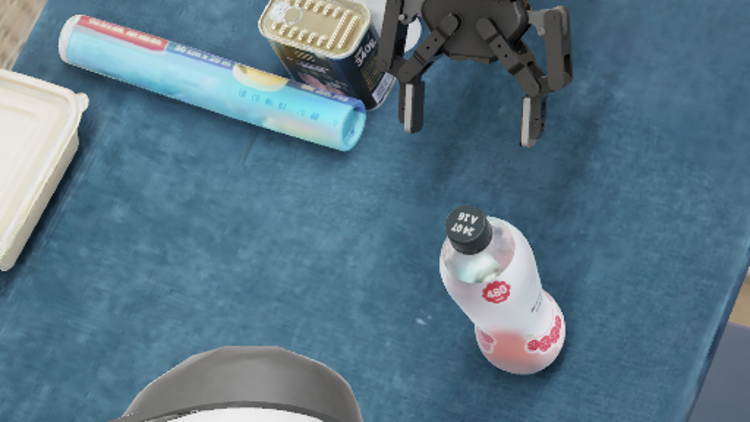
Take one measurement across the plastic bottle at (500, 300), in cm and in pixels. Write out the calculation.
Physical size ≈ 5.9 cm
Edge pixels: (467, 316), (540, 281)
Size in the image = √((540 - 467)² + (316 - 281)²) = 81 px
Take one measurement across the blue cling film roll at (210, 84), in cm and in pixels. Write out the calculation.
Physical size ≈ 4.6 cm
Edge pixels: (203, 108), (219, 57)
Size in the image = √((219 - 203)² + (108 - 57)²) = 53 px
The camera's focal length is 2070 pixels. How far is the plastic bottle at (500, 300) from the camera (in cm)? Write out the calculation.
Depth = focal length × physical size / size in the image = 2070 × 5.9 / 81 = 150.8 cm
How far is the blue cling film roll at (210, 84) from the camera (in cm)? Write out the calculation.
Depth = focal length × physical size / size in the image = 2070 × 4.6 / 53 = 179.7 cm
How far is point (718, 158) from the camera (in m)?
1.656
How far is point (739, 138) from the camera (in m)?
1.659
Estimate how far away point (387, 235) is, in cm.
170.7
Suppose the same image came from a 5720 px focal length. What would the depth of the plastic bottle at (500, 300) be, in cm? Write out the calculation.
Depth = focal length × physical size / size in the image = 5720 × 5.9 / 81 = 416.6 cm
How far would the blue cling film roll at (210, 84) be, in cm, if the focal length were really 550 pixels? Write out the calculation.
Depth = focal length × physical size / size in the image = 550 × 4.6 / 53 = 47.7 cm
